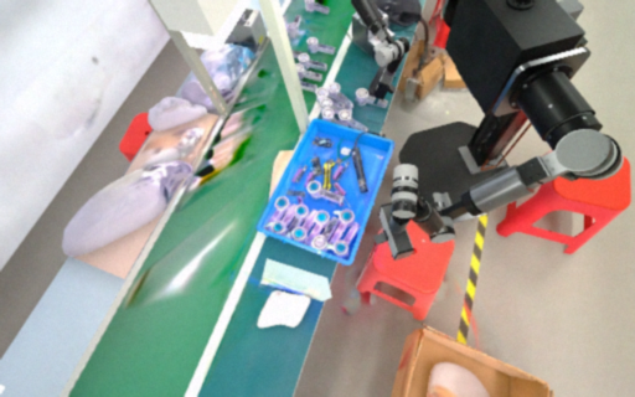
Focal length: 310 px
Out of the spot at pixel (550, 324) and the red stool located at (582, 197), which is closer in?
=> red stool located at (582, 197)
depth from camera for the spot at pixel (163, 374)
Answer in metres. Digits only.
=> 1.1
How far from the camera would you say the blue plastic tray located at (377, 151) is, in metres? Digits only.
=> 1.3
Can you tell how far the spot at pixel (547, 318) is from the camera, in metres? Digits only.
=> 1.6
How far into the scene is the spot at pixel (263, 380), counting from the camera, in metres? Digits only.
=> 1.0
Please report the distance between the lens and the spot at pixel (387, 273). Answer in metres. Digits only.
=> 1.3
